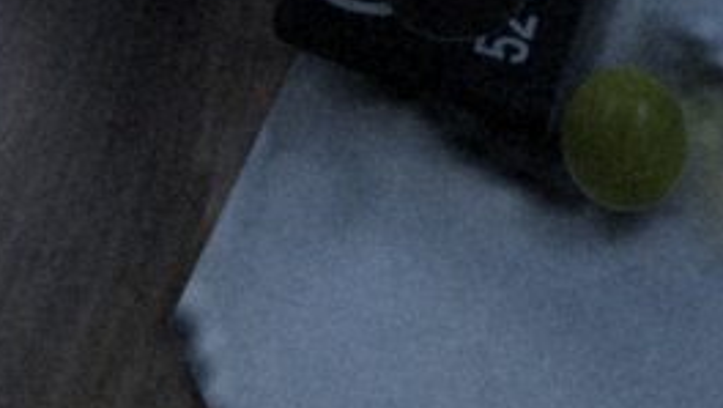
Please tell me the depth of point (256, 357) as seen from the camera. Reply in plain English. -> The camera is 59.0 cm from point (256, 357).
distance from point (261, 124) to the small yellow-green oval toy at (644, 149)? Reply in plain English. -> Approximately 14.7 cm.
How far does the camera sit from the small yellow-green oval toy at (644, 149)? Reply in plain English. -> 56.5 cm or so.
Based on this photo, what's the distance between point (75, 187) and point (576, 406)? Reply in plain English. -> 19.9 cm or so.
